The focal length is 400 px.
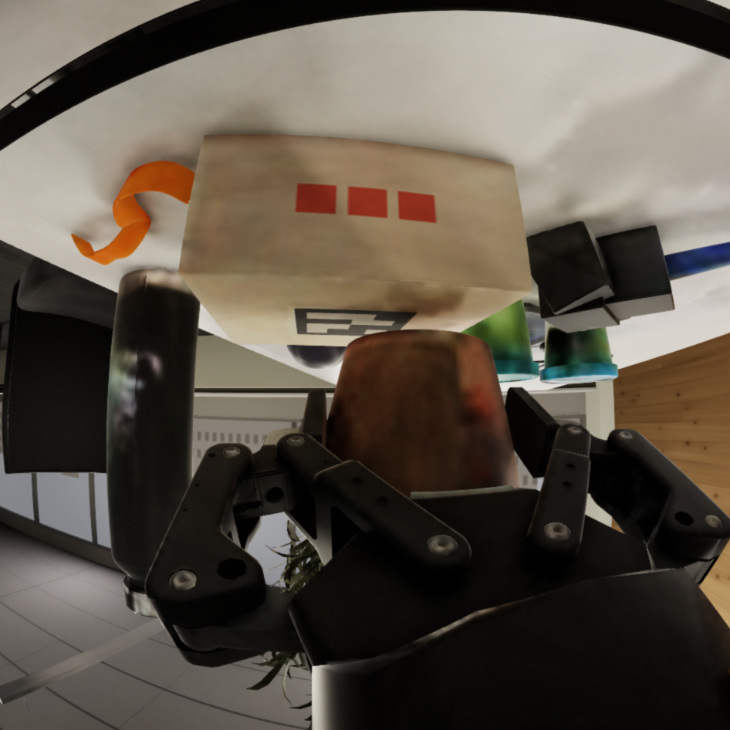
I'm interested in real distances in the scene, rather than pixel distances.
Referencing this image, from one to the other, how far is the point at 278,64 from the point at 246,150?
40mm

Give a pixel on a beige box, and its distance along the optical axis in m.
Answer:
(383,248), 0.138 m

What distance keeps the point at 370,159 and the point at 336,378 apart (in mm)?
903

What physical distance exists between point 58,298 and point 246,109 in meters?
1.160

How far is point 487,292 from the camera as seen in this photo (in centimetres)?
14.9

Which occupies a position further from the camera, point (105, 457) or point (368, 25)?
point (105, 457)

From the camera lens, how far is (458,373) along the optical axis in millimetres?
139

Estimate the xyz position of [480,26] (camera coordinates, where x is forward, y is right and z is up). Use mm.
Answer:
(85, 34, 98)

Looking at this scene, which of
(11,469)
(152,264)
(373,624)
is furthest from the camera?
(11,469)

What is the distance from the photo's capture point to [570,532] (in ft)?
0.237

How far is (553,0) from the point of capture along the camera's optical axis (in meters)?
0.075

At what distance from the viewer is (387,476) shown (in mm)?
127

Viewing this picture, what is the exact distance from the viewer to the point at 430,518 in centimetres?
7.9

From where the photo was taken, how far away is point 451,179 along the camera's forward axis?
148 millimetres

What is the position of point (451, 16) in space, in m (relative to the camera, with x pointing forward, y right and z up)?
(0.082, 0.025, 0.098)

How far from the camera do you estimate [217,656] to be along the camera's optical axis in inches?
2.64

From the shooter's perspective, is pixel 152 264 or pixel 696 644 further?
pixel 152 264

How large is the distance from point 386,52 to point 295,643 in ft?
0.513
